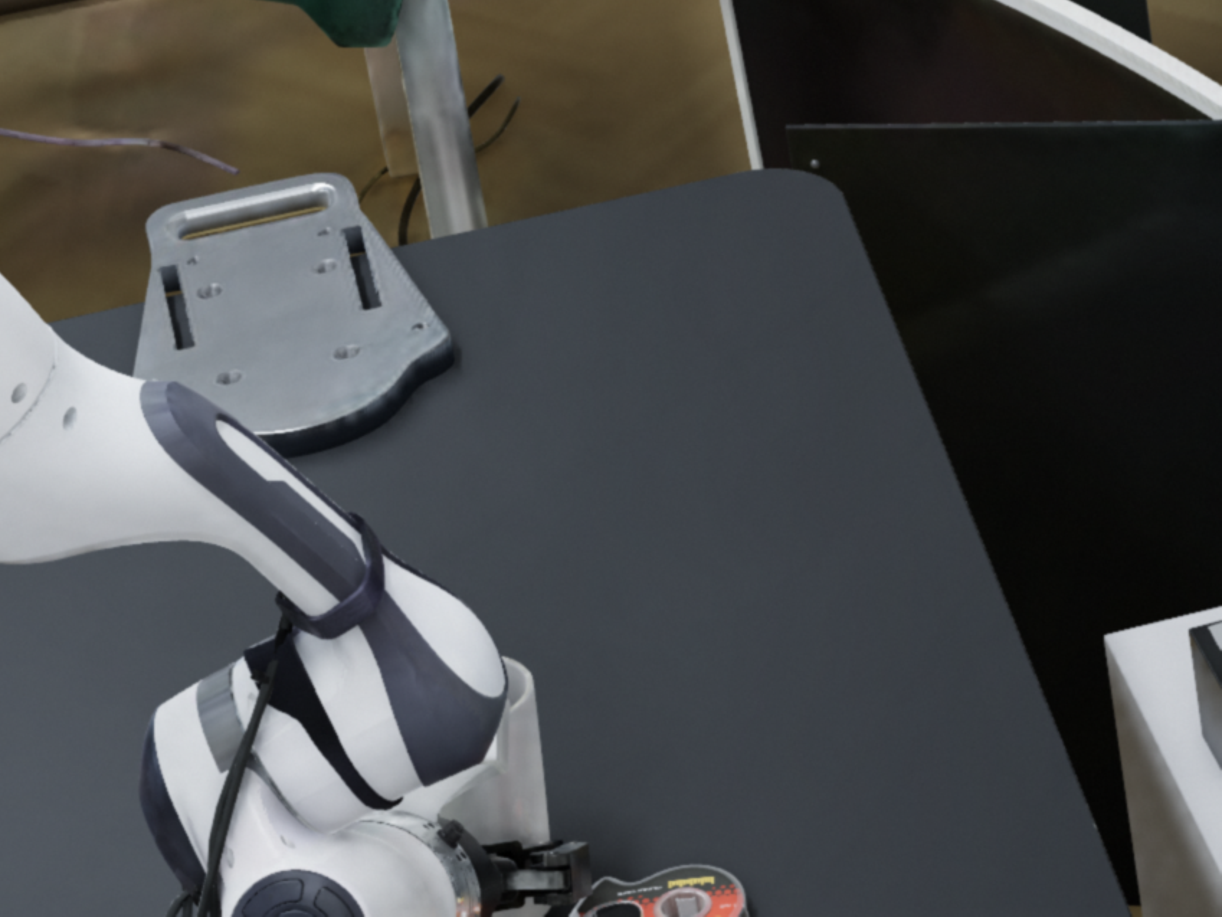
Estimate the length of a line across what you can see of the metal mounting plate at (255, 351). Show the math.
Actual span ≈ 17.0 cm
Edge pixels: (136, 352), (418, 289)
Span in the image = sqrt((418 - 136)^2 + (352 - 289)^2) = 289 px
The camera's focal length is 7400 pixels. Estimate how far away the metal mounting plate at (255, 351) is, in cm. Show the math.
Depth = focal length * actual span / span in the image = 7400 * 17.0 / 289 = 435.3 cm
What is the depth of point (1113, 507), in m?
4.84
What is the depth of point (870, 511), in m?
4.12
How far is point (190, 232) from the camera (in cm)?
449.5
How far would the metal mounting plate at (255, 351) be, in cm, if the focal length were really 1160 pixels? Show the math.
Depth = focal length * actual span / span in the image = 1160 * 17.0 / 289 = 68.2 cm
